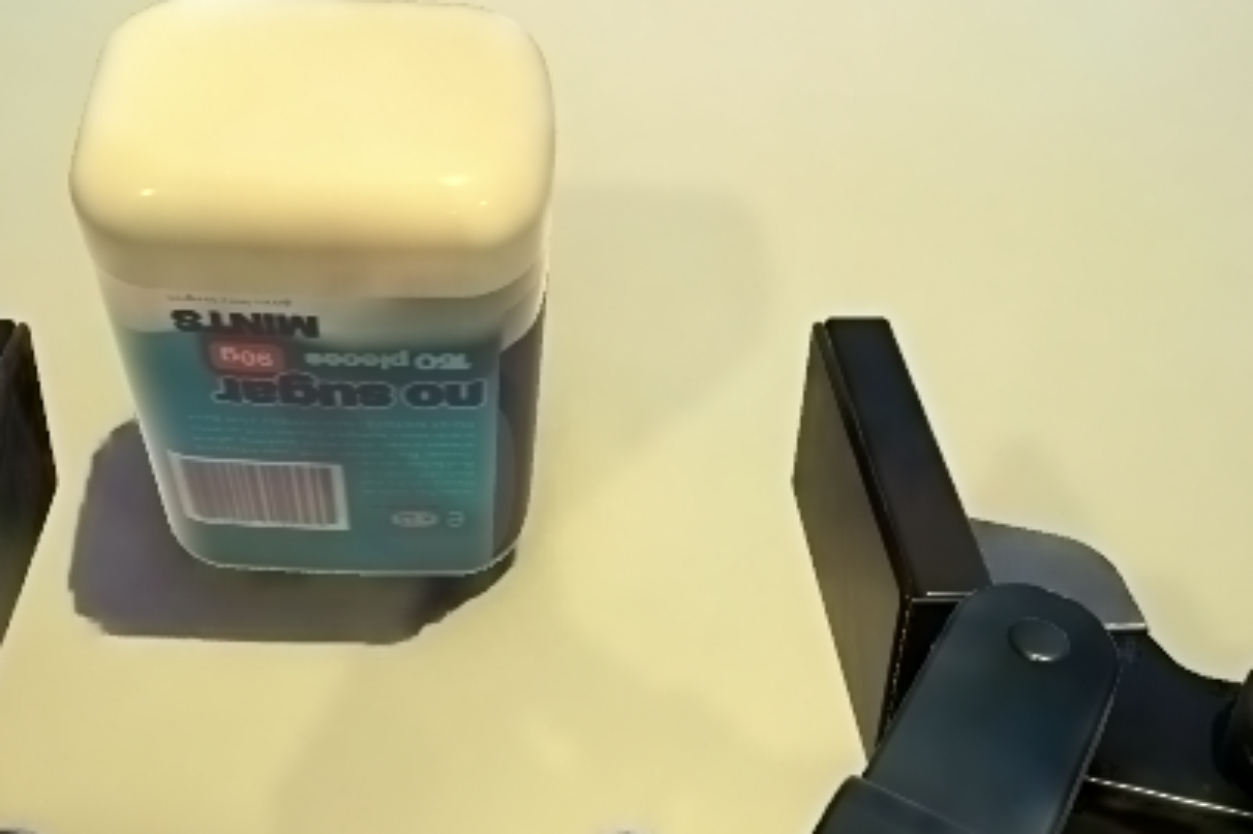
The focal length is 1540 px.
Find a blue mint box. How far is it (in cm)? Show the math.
Pixel: (283, 392)
Endpoints: (96, 285), (545, 285)
Apparent size = 545 - 96 = 449 px
Actual size: about 5.5 cm
Distance = focal length * actual size / apparent size = 1540 * 5.5 / 449 = 18.9 cm
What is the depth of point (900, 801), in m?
0.093
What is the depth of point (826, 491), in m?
0.142
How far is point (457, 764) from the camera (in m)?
0.230
